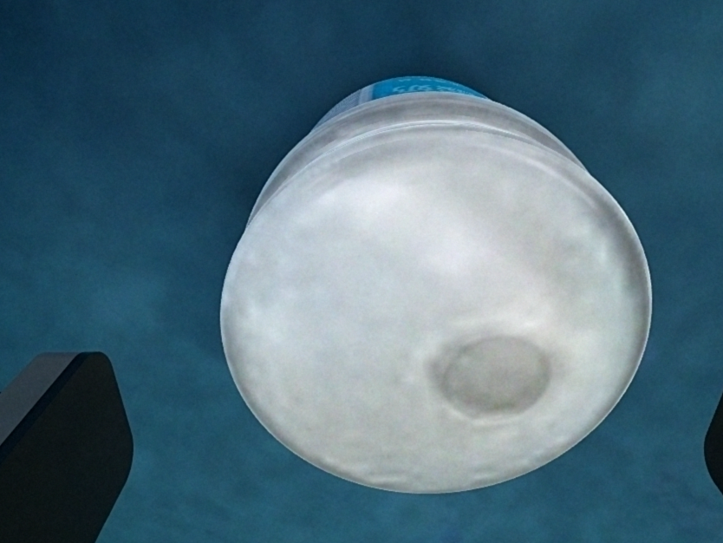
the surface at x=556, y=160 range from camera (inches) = 2.9
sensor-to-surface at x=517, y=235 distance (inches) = 2.9
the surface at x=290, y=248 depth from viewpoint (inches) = 3.0
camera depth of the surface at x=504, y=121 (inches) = 3.4
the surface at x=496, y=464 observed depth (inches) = 3.7
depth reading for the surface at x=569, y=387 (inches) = 3.4
